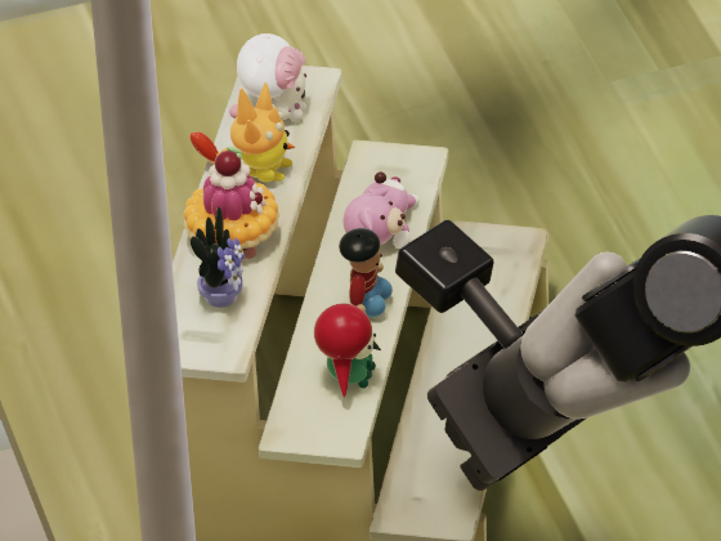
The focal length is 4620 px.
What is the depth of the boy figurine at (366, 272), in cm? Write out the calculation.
Real size: about 5.6 cm
Endpoints: (357, 228), (375, 316)
Size in the image = sqrt((375 - 357)^2 + (316 - 228)^2) = 90 px
Distance from the camera = focal length * real size / size in the image = 4620 * 5.6 / 90 = 287.5 cm
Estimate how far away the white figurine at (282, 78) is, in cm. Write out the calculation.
Real size: about 5.0 cm
Endpoints: (242, 47), (304, 95)
Size in the image = sqrt((304 - 242)^2 + (95 - 47)^2) = 78 px
Distance from the camera = focal length * real size / size in the image = 4620 * 5.0 / 78 = 296.2 cm
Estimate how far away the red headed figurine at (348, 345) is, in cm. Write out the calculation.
Real size: about 5.5 cm
Endpoints: (331, 305), (367, 386)
Size in the image = sqrt((367 - 331)^2 + (386 - 305)^2) = 89 px
Distance from the camera = focal length * real size / size in the image = 4620 * 5.5 / 89 = 285.5 cm
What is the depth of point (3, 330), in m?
2.973
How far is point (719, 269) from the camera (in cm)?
254.3
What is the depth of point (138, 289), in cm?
203.0
